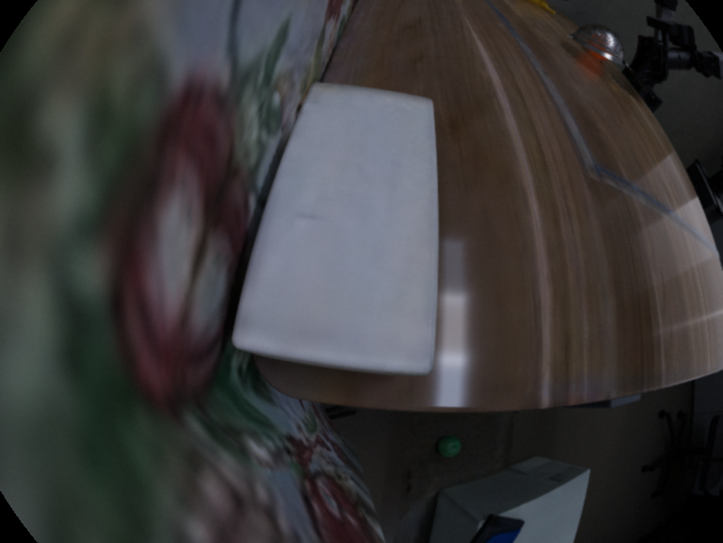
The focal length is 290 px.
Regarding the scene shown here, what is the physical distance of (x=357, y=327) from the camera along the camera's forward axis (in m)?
0.095

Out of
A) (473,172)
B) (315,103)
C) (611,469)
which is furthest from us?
(611,469)

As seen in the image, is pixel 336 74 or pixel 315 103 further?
pixel 336 74

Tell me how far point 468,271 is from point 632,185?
0.287 meters

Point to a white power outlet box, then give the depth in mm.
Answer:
[317, 299], 97 mm

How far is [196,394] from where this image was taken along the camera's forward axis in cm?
8.6

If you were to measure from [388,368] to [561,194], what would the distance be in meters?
0.210

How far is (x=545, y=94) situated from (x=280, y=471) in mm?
424

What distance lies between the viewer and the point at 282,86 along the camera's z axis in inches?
5.44

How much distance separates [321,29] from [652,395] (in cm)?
222.3

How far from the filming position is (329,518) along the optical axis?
120 millimetres

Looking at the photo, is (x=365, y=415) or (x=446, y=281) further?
(x=365, y=415)

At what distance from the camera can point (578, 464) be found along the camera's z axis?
34.60 inches

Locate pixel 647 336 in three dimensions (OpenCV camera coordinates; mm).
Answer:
(249, 56, 162)

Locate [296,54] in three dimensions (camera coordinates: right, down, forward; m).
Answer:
(-0.037, -0.123, 0.131)

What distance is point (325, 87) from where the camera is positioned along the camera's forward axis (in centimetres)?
13.7

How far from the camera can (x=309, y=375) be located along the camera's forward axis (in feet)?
0.430

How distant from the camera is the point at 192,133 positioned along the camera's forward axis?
6.5 cm

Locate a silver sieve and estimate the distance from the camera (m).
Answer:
(575, 37), 0.338 m
